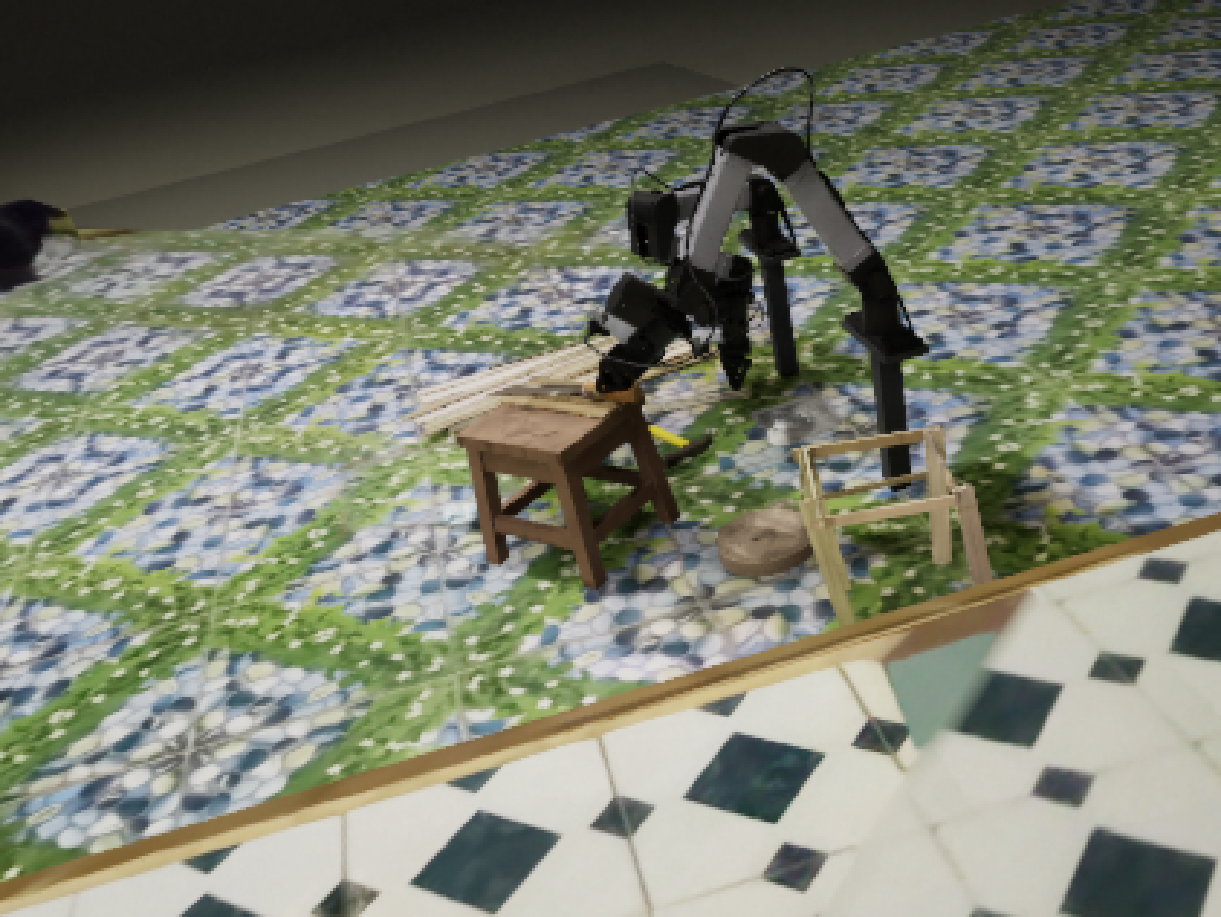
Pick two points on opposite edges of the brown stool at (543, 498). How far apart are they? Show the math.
True size ≈ 34.8 cm
Edge pixels: (477, 515), (663, 468)
Size in pixels = √((663 − 477)² + (515 − 468)²) = 192 px
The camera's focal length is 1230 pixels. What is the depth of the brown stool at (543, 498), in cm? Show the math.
Depth = focal length × true size ÷ size in pixels = 1230 × 34.8 ÷ 192 = 222.9 cm
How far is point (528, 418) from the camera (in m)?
2.160
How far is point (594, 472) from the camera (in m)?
2.351
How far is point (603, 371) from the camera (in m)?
2.057
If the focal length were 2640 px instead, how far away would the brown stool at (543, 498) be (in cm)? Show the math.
Depth = focal length × true size ÷ size in pixels = 2640 × 34.8 ÷ 192 = 478.5 cm
